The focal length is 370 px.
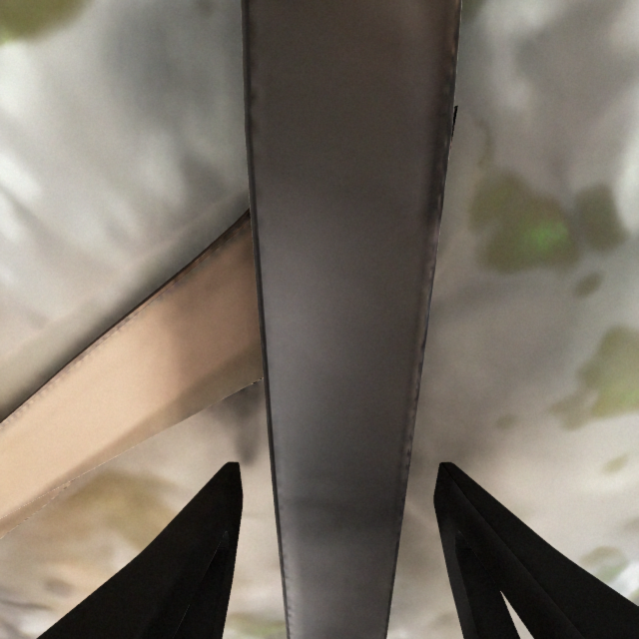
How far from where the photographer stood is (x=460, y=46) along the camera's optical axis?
0.063 meters

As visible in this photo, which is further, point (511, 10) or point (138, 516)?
point (138, 516)

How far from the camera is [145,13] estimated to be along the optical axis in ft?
0.201

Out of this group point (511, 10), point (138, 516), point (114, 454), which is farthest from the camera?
point (138, 516)

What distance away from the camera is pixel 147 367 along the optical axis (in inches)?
3.18

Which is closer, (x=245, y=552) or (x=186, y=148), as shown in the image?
(x=186, y=148)

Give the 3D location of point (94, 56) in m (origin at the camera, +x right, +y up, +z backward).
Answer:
(-0.039, 0.045, -0.063)

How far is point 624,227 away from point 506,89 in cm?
3.8

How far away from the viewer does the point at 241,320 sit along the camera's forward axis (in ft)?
0.250

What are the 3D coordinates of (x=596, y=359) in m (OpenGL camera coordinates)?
(0.066, -0.010, -0.088)

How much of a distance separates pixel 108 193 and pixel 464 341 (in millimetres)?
82

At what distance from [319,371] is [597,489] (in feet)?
0.325

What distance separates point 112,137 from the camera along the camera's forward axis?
0.069 metres

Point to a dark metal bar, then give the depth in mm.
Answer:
(332, 67), 44 mm

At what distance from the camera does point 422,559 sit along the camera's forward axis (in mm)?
117

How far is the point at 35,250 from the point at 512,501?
5.40 inches

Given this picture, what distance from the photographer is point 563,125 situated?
0.068 meters

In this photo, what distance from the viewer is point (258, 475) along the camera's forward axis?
0.103 meters
